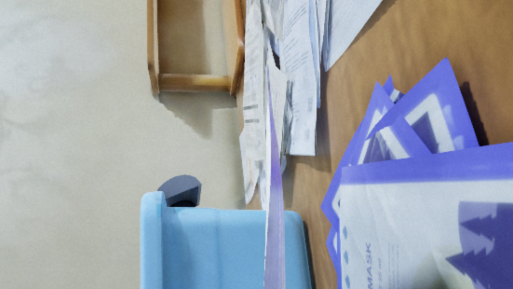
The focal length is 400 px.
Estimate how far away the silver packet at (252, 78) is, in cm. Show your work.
True span ≈ 17.3 cm
Opposite edges: (251, 0), (255, 160)
Apparent span = √((255 − 251)² + (160 − 0)²) = 160 px
Distance = focal length × true span / apparent span = 400 × 17.3 / 160 = 43.2 cm
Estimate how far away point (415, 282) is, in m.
0.152
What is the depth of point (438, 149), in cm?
15.0
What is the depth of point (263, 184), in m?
0.499
